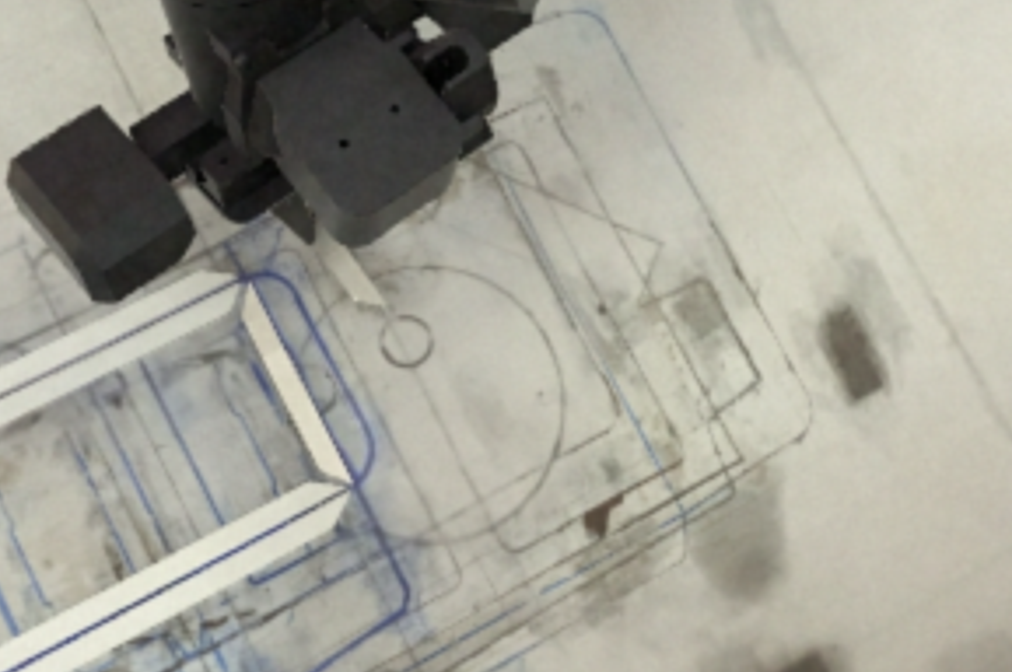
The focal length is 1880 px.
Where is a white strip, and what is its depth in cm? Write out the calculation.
Location: (257, 330)
Edge pixels: (245, 298), (336, 475)
Size in the image = sqrt((336 - 245)^2 + (475 - 298)^2) = 199 px
Physical size ≈ 7.7 cm
Depth = focal length * physical size / size in the image = 1880 * 7.7 / 199 = 72.7 cm
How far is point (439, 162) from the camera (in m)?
0.58
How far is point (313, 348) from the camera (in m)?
0.74
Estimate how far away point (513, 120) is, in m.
0.78
